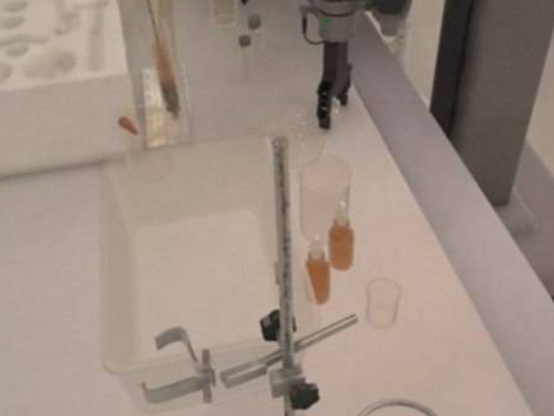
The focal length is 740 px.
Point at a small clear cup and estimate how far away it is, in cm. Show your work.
Position in the image: (387, 308)
Opposite edges: (384, 279), (384, 328)
Size in pixels = 328 − 279 = 49 px
Actual size ≈ 6.1 cm
Depth = focal length × actual size / size in pixels = 740 × 6.1 / 49 = 92.1 cm
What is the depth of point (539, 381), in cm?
86.7
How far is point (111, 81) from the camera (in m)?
1.07
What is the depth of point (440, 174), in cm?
113.5
